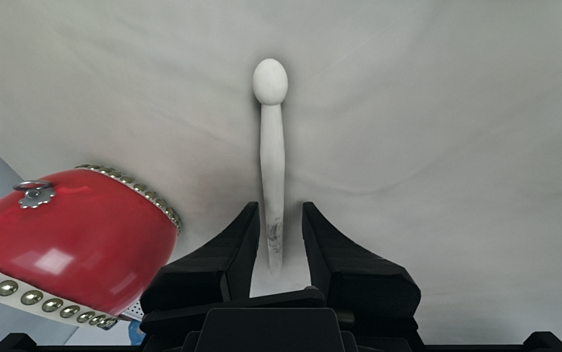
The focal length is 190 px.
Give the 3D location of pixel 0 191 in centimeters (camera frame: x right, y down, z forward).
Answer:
(-40.6, 2.2, 27.3)

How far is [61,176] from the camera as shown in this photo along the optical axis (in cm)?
15.6

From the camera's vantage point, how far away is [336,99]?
8.3 centimetres

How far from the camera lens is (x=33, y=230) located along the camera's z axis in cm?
12.5

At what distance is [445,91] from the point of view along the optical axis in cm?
7.0

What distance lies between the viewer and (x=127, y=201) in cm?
16.3

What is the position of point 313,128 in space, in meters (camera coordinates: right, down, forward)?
(0.017, -0.024, 0.095)

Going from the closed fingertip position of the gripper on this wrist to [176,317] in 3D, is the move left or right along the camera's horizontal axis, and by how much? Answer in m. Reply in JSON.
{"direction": "left", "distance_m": 0.027}

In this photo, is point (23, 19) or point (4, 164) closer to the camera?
point (23, 19)

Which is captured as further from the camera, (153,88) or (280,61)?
(153,88)

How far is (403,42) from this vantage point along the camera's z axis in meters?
0.064

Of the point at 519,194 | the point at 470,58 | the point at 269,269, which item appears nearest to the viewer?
the point at 470,58

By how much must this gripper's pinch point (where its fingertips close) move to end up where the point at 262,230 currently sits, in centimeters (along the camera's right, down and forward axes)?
(-1.7, 2.8, 5.7)

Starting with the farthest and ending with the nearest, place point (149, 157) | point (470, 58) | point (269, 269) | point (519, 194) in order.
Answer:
1. point (269, 269)
2. point (149, 157)
3. point (519, 194)
4. point (470, 58)

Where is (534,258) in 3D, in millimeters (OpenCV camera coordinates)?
(150, 49, 111)

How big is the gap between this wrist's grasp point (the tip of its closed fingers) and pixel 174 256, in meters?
0.313

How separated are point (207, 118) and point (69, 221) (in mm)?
130

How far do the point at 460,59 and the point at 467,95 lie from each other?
0.014m

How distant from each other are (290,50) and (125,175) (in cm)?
19.8

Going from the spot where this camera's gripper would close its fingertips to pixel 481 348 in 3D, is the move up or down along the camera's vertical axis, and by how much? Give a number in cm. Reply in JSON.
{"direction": "down", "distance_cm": 2.7}

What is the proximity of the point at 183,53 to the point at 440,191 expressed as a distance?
0.477ft

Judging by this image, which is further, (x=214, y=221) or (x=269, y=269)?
(x=269, y=269)

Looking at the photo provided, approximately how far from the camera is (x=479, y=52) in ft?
0.200

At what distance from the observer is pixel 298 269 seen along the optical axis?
0.223 metres

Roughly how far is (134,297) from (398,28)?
255 mm

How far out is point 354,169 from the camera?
0.105 meters

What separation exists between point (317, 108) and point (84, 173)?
20.6 cm
